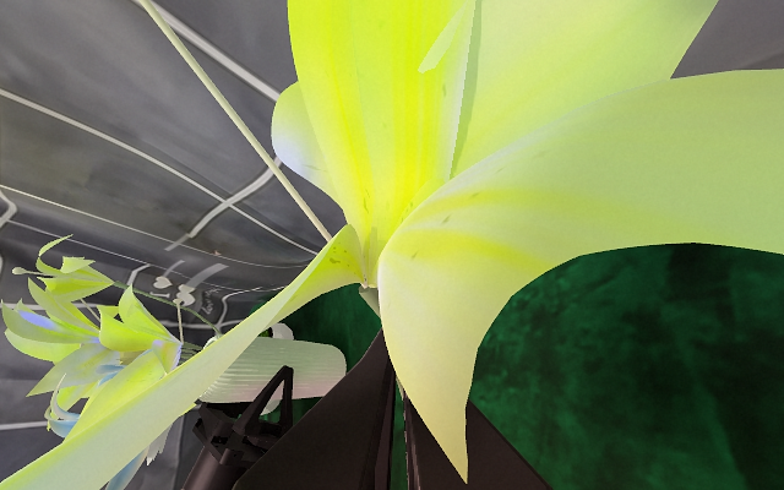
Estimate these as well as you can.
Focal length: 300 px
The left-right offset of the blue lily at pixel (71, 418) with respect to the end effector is 269 millimetres to the left.
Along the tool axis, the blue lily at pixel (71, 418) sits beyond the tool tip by 57 millimetres.
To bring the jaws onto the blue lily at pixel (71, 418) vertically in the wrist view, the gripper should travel 157 millimetres down.
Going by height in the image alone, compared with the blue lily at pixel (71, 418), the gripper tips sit higher.
